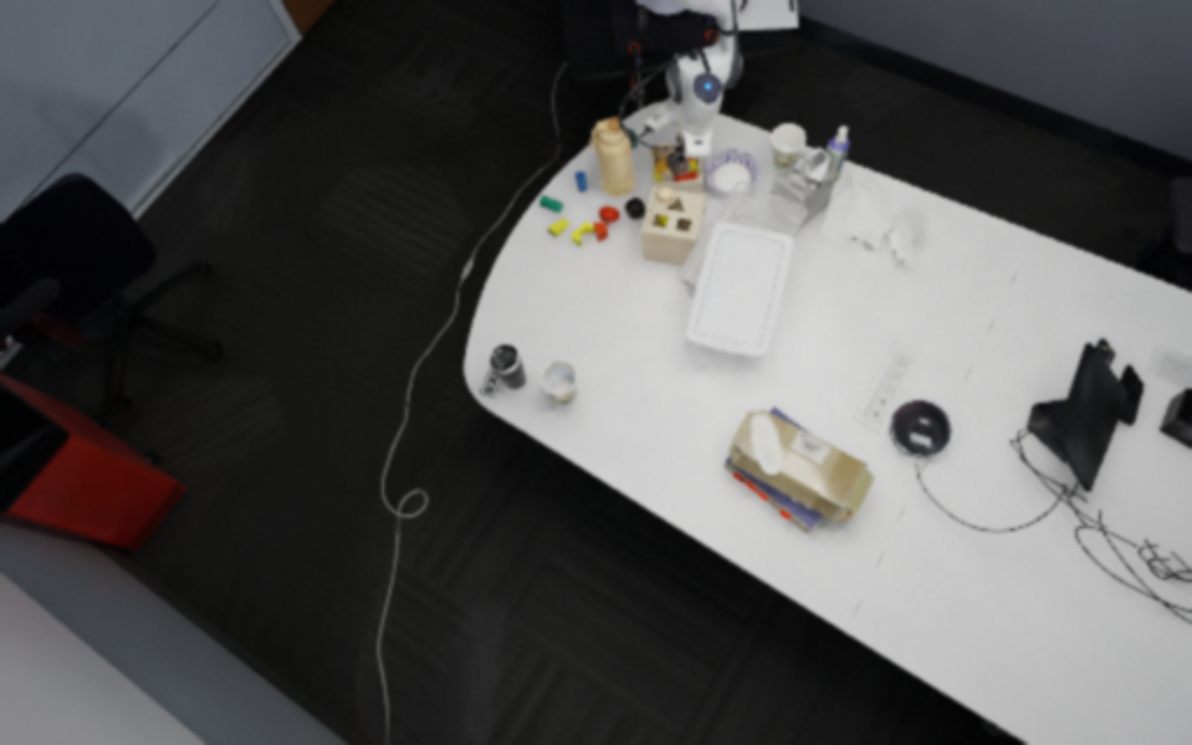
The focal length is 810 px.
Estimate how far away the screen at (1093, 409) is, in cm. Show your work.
Physical size ≈ 22.0 cm
Opposite edges: (1054, 455), (1119, 380)
Apparent size = sqrt((1119 - 1054)^2 + (455 - 380)^2) = 99 px
Distance from the camera = focal length * physical size / apparent size = 810 * 22.0 / 99 = 180.0 cm
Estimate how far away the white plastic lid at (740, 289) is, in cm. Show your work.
Physical size ≈ 20.4 cm
Opposite edges: (698, 279), (781, 299)
Apparent size = sqrt((781 - 698)^2 + (299 - 279)^2) = 85 px
Distance from the camera = focal length * physical size / apparent size = 810 * 20.4 / 85 = 194.4 cm
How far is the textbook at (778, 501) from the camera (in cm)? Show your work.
Physical size ≈ 23.3 cm
Opposite edges: (726, 469), (814, 523)
Apparent size = sqrt((814 - 726)^2 + (523 - 469)^2) = 103 px
Distance from the camera = focal length * physical size / apparent size = 810 * 23.3 / 103 = 183.2 cm
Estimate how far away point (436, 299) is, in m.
2.98
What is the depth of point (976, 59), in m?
2.91
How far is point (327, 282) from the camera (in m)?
3.05
